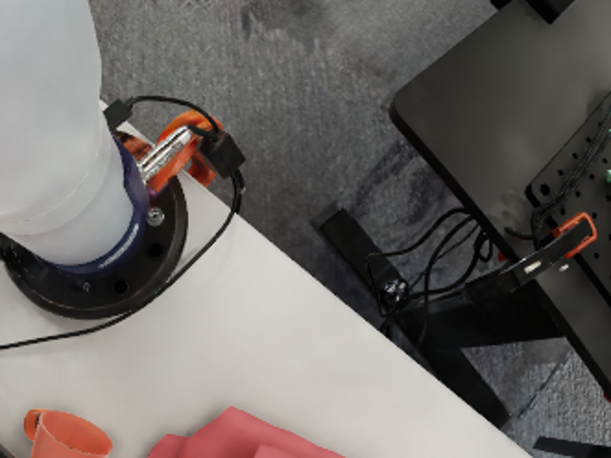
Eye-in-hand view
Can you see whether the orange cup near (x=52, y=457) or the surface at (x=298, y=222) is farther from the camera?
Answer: The surface at (x=298, y=222)
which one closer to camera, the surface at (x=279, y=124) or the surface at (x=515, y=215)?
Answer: The surface at (x=515, y=215)
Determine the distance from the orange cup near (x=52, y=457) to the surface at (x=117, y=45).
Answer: 1.140 meters
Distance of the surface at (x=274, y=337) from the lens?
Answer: 0.445 meters
